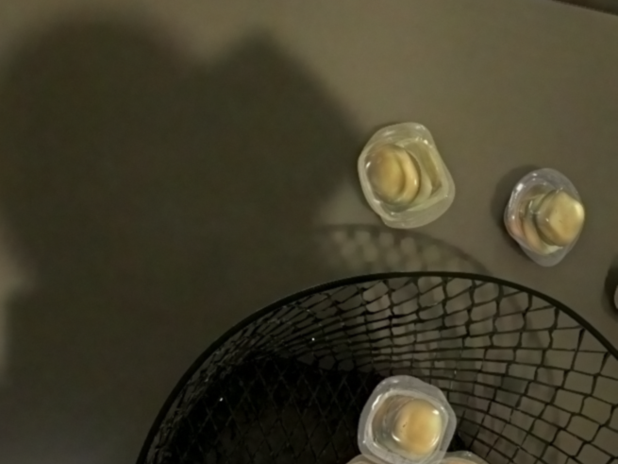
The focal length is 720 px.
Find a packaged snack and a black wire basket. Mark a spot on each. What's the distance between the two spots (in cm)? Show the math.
Packaged snack: pixel (416, 170), depth ~ 32.0 cm
Black wire basket: pixel (258, 361), depth ~ 33.0 cm
Difference across the image ~ 11.0 cm
Depth difference = 33.0 - 32.0 = 1.0 cm
Distance = sqrt(difference across the image**2 + depth difference**2) = sqrt(11.0**2 + 1.0**2) = 11.0 cm
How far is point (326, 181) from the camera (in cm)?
35.3
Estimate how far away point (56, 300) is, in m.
0.317
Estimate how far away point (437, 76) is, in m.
0.375
